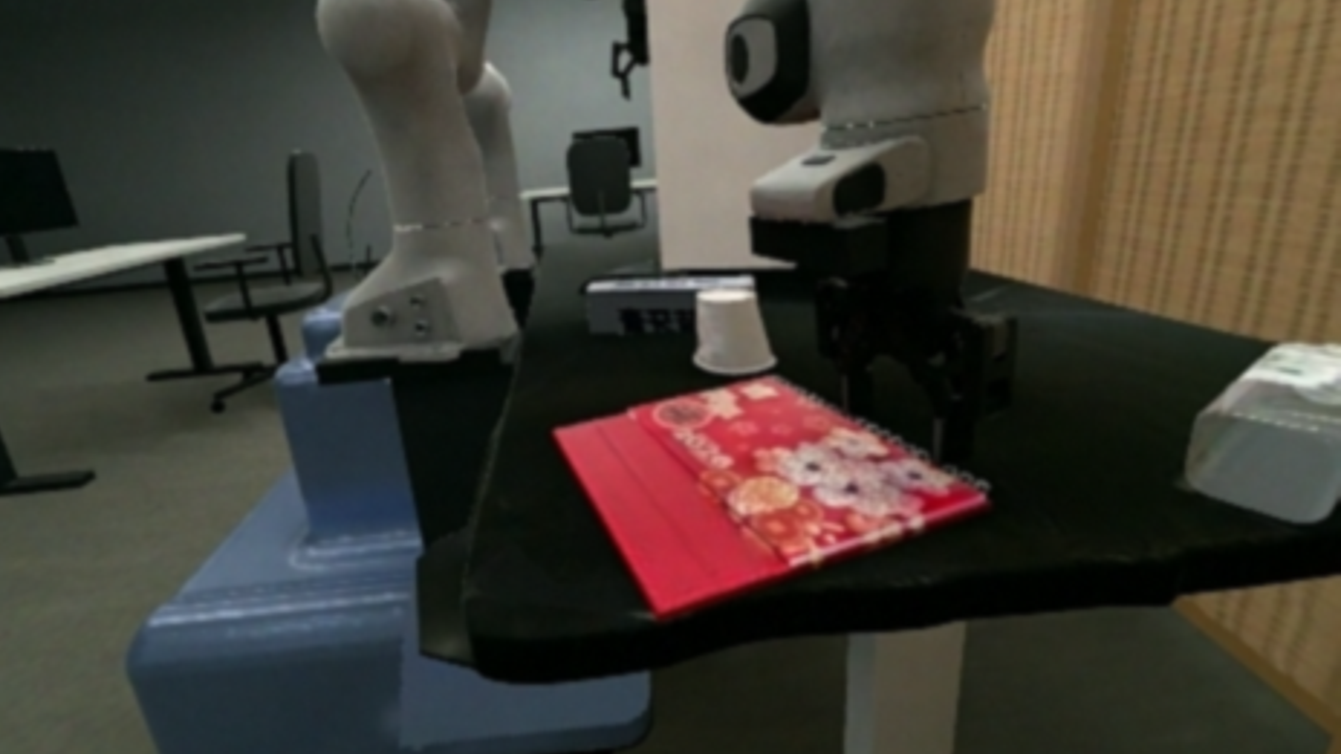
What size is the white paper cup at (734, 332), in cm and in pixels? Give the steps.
True size ≈ 8.5 cm
Opposite edges: (734, 288), (734, 372)
Apparent size = 372 - 288 = 84 px
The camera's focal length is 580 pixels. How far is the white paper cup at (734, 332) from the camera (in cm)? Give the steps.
Depth = focal length * true size / apparent size = 580 * 8.5 / 84 = 58.7 cm
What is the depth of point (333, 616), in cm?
77.8
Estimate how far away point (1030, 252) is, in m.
1.353
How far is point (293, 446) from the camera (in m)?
0.885
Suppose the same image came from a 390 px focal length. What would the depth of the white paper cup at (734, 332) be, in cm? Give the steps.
Depth = focal length * true size / apparent size = 390 * 8.5 / 84 = 39.5 cm
